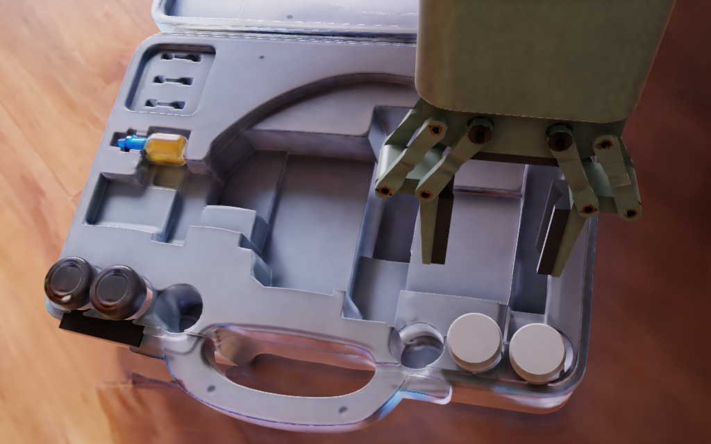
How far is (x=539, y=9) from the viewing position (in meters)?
0.29

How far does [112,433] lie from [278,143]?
0.839 feet

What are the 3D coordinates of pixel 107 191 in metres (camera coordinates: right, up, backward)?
(-0.187, 0.023, -0.586)

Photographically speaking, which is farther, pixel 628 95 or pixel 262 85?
pixel 262 85

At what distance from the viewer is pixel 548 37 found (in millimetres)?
299

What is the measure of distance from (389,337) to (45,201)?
37.7 centimetres

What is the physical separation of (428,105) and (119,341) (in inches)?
11.58

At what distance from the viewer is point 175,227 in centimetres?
57.1

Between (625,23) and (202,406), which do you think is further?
(202,406)

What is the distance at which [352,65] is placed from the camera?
577 mm

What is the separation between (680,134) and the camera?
0.60 metres

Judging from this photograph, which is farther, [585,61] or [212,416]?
[212,416]

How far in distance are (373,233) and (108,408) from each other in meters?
0.25

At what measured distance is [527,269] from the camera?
53.2cm

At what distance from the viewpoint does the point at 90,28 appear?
30.48 inches

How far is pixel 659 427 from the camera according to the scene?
519mm

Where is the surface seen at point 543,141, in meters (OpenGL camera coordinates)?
(0.084, 0.036, -0.347)
